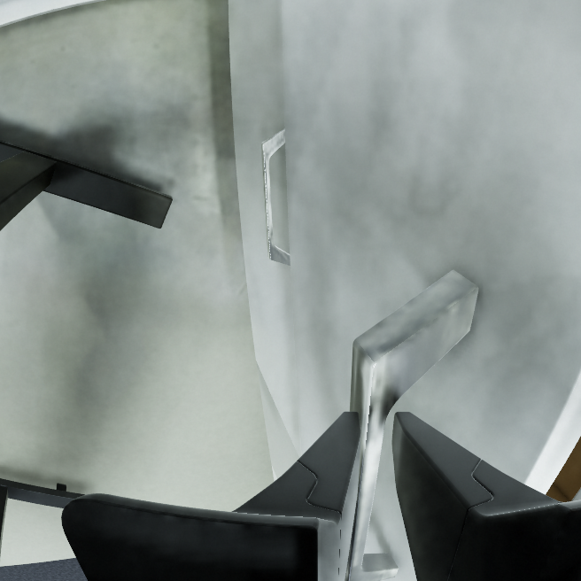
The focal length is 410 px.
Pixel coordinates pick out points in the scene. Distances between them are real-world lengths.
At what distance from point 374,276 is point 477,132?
0.072 metres

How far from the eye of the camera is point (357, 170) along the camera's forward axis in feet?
0.462

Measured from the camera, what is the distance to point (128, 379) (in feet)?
3.399

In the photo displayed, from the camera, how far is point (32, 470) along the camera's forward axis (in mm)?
1052

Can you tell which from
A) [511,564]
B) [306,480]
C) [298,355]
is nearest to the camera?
[511,564]

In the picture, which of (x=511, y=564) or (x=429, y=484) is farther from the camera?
(x=429, y=484)

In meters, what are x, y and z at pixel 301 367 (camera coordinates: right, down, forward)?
(0.007, 0.052, 0.272)

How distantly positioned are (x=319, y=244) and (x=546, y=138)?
0.136 m

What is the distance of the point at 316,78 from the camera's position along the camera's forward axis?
158 millimetres

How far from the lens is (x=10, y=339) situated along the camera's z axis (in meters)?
0.871

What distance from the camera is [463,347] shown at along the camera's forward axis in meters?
0.099

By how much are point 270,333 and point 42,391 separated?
711 mm

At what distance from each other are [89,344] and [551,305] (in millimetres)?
1061

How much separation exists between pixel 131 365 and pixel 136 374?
1.29 inches

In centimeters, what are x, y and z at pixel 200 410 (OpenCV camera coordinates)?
(-27.3, 35.3, 116.0)

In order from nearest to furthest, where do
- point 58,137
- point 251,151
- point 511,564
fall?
point 511,564 < point 251,151 < point 58,137

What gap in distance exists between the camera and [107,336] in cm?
96.3

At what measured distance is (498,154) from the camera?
75mm

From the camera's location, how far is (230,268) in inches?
39.24

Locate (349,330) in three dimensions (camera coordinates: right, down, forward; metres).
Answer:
(0.026, 0.018, 0.177)

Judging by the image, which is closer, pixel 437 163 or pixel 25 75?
pixel 437 163

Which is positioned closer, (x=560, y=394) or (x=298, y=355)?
(x=560, y=394)

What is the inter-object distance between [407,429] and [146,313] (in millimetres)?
969
